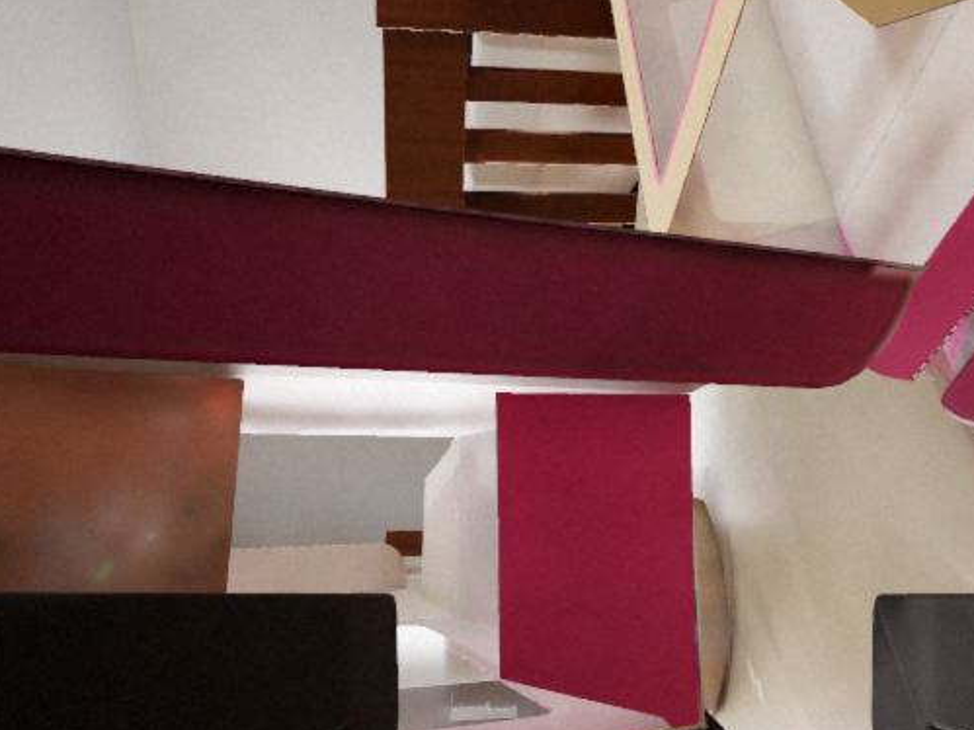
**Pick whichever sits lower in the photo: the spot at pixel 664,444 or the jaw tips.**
the jaw tips

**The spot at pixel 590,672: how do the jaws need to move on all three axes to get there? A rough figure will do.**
left by 0 cm, then down by 1 cm, then forward by 3 cm

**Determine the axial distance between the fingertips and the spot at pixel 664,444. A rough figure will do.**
approximately 4 cm

